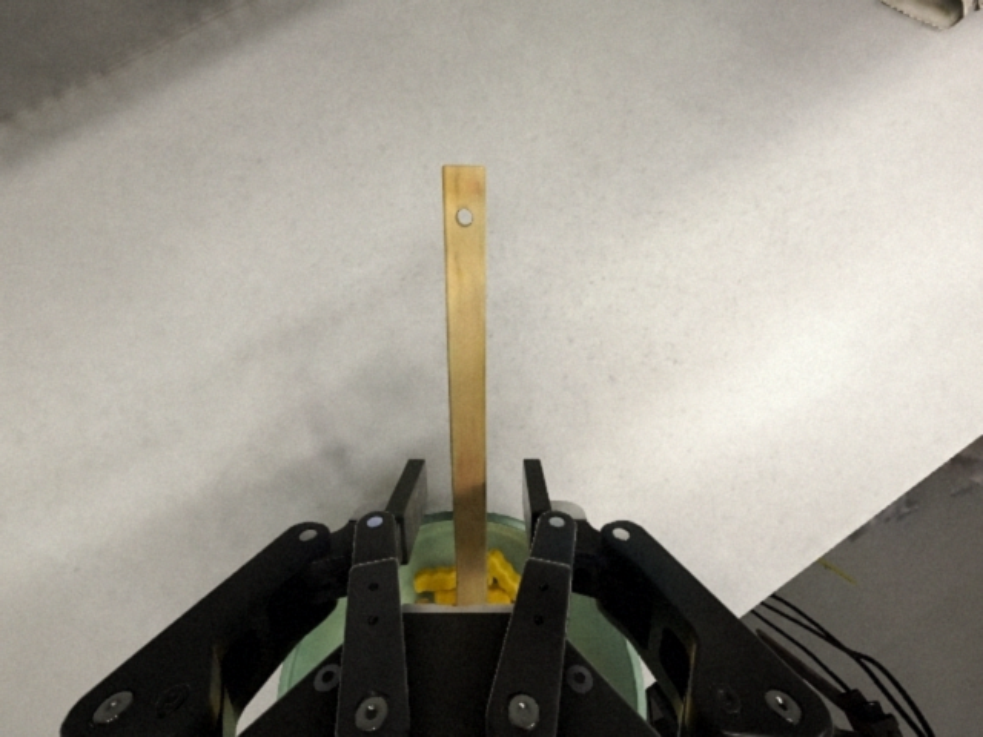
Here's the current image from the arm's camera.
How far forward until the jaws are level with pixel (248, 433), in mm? 105 mm along the approach axis.
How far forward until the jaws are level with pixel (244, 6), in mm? 254 mm along the approach axis.
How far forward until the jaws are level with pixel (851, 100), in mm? 219 mm along the approach axis.
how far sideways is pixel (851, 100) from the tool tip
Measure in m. My estimate is 0.306 m right.
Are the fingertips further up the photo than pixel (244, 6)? No.
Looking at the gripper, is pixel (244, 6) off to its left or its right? Left for pixel (244, 6).
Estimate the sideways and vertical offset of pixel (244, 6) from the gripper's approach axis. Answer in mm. Shift 205 mm left and 300 mm up.
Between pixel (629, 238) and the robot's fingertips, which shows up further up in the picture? Pixel (629, 238) is further up in the picture.
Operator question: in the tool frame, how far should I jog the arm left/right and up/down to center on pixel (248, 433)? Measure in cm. It's 16.8 cm left and 2.9 cm down in the gripper's frame.
